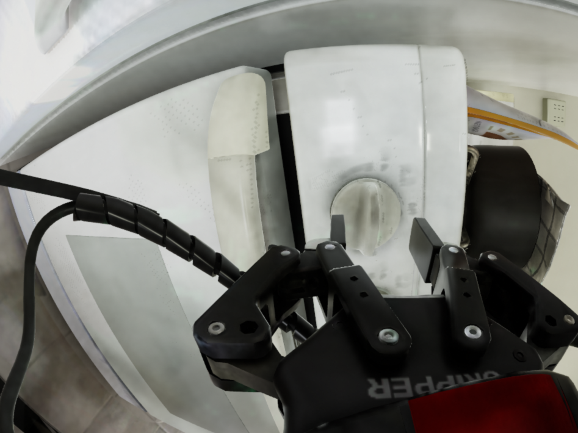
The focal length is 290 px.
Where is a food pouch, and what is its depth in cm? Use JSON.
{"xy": [497, 113], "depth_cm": 20.8}
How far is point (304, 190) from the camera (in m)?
0.20
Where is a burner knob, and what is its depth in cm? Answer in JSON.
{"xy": [370, 198], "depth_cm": 17.3}
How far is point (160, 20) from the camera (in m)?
0.12
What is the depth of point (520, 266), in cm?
28.9
